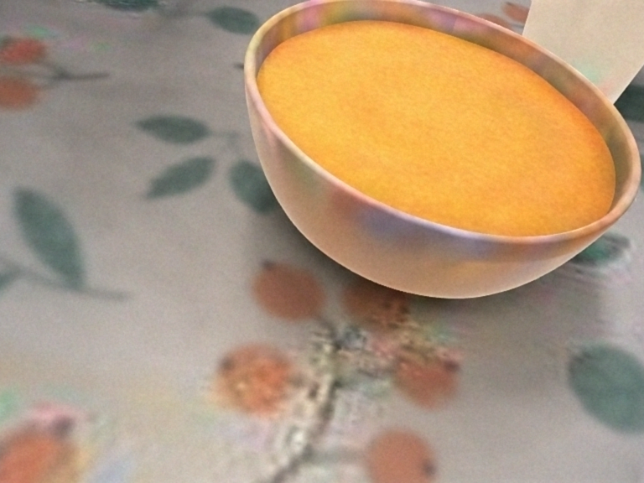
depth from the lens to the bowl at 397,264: 17.4 cm
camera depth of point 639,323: 22.6 cm
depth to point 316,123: 19.1 cm
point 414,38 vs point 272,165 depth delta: 5.7 cm
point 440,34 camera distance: 24.4 cm
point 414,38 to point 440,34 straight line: 1.2 cm
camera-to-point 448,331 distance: 20.6 cm
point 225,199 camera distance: 22.7 cm
